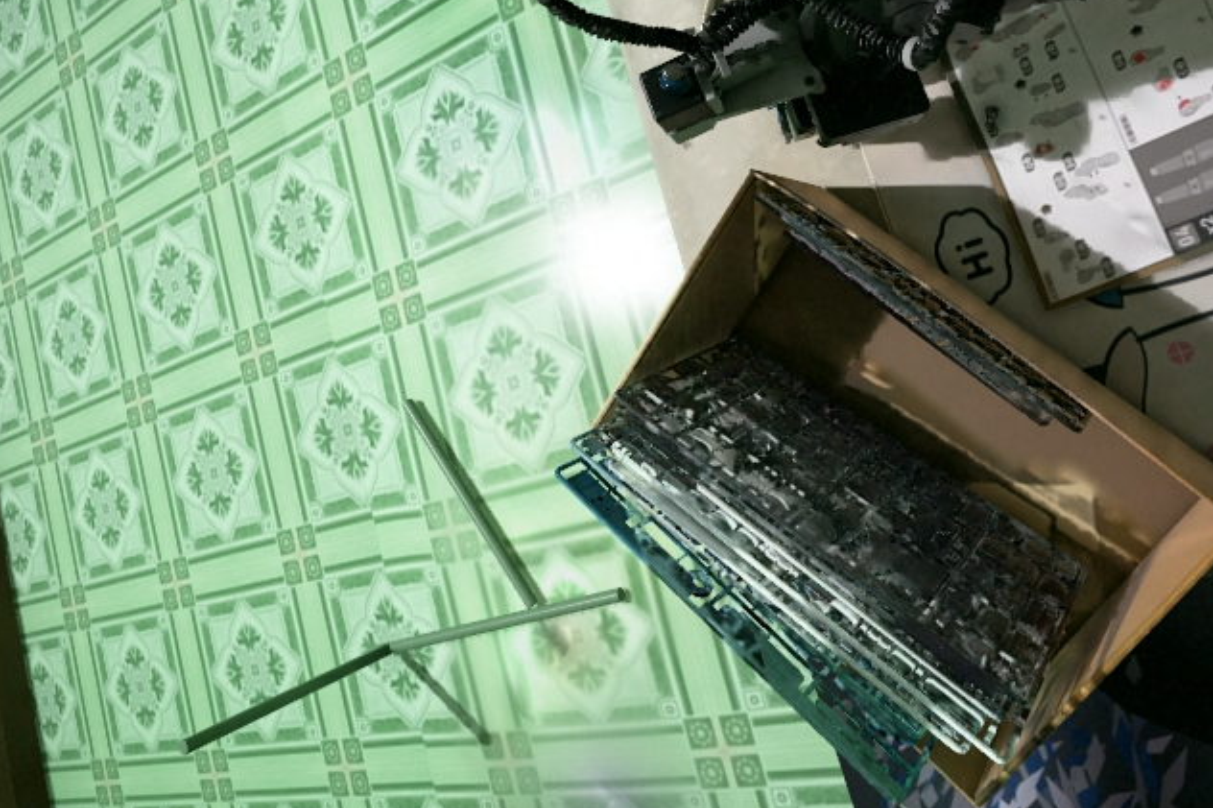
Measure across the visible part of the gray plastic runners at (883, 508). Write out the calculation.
True size ≈ 26.2 cm
Opposite edges: (683, 358), (1057, 639)
Size in the image = √((1057 − 683)² + (639 − 358)²) = 468 px
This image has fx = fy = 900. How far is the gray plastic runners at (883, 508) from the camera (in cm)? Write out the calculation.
Depth = focal length × true size / size in the image = 900 × 26.2 / 468 = 50.4 cm
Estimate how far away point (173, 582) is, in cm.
143.2
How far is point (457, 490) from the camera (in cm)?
111.3
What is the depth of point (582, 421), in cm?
104.4
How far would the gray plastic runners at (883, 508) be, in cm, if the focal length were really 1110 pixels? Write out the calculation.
Depth = focal length × true size / size in the image = 1110 × 26.2 / 468 = 62.1 cm
